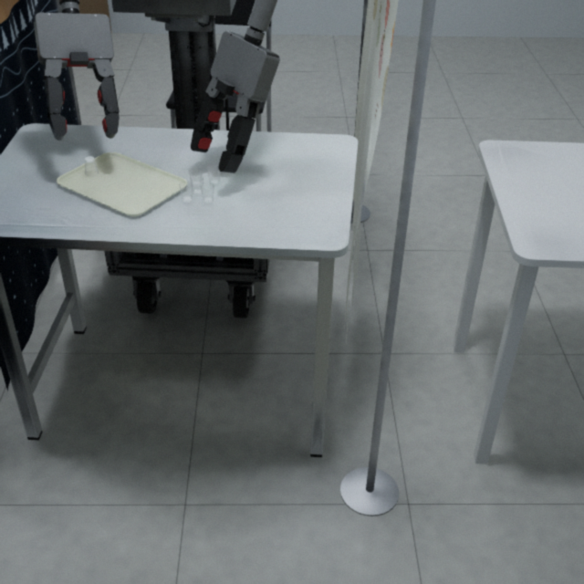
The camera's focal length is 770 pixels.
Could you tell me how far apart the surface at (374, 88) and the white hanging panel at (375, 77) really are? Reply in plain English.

The distance separating the surface at (374, 88) and the white hanging panel at (375, 77) is roughly 0.04 m.

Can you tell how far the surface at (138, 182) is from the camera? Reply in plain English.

The camera sees the surface at (138, 182) at a depth of 1.95 m.

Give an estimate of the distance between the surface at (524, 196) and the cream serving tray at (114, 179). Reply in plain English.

distance from the surface at (524, 196) to the cream serving tray at (114, 179) is roughly 1.03 m

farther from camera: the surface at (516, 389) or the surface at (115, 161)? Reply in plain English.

Depth comparison of the surface at (516, 389) and the surface at (115, 161): the farther is the surface at (516, 389).

